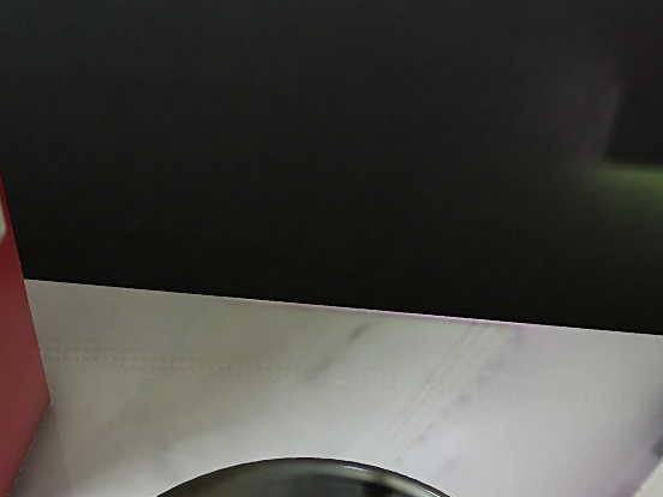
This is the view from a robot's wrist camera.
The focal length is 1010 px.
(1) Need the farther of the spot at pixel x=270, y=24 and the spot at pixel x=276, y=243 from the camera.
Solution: the spot at pixel x=276, y=243
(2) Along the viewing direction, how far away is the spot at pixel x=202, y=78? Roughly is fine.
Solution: 5 feet
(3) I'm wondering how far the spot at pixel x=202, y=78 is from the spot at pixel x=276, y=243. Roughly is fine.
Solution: 1 foot
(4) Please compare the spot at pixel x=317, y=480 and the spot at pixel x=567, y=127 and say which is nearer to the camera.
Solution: the spot at pixel x=317, y=480
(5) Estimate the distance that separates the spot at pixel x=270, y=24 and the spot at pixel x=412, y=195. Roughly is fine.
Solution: 1 foot
